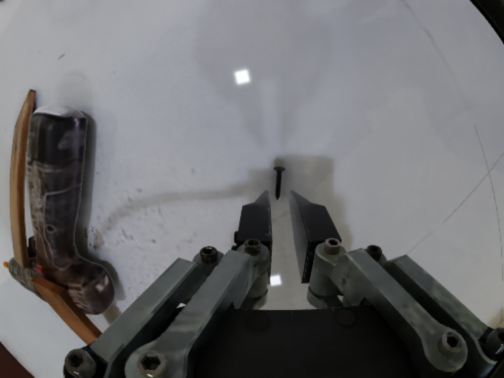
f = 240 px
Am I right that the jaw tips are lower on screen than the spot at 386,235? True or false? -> false
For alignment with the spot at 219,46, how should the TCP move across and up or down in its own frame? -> left: 4.1 cm; up: 9.2 cm
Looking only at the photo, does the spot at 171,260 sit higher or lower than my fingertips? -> lower
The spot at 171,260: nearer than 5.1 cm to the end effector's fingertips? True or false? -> false
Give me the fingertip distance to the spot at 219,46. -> about 11.0 cm
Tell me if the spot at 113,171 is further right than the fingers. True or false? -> false
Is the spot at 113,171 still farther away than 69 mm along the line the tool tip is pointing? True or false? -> false
